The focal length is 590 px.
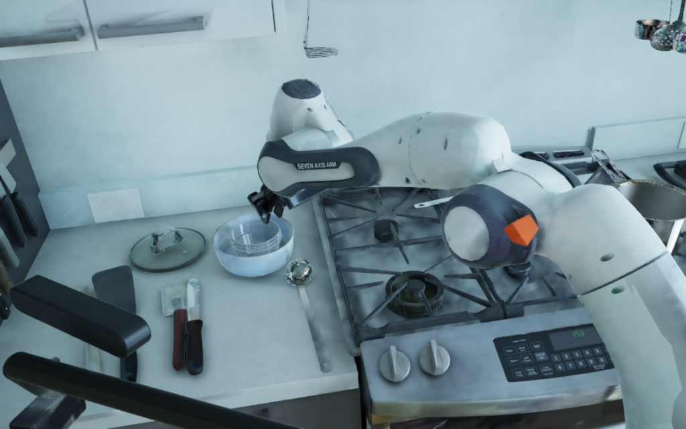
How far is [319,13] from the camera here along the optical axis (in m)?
1.343

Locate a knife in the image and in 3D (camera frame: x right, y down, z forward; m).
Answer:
(20,206), at (-0.697, -0.017, 1.284)

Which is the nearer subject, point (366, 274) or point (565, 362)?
point (565, 362)

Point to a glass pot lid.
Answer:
[169, 250]

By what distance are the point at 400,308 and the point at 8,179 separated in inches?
33.86

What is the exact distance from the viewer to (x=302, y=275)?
1248 mm

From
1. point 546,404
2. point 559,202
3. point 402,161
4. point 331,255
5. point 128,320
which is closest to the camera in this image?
point 128,320

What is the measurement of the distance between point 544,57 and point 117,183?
1.102 m

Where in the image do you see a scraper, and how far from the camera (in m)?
(173,295), 1.222 m

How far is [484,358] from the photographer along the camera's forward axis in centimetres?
102.1

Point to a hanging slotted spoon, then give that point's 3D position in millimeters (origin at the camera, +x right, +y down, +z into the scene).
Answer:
[676, 25], at (697, -394, 1243)

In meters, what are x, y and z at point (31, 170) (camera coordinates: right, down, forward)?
(-0.737, -0.104, 1.406)

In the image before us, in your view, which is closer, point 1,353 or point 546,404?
point 546,404

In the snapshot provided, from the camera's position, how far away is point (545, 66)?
4.918 feet

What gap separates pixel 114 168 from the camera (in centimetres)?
145.2

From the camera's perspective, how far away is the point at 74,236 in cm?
144.7

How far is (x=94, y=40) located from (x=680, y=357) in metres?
0.960

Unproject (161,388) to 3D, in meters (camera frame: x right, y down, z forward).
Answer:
(-0.310, 0.297, 1.014)

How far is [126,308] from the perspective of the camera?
46.49 inches

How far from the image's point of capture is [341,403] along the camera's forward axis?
1.082 meters

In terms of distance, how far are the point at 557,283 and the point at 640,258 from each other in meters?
0.644
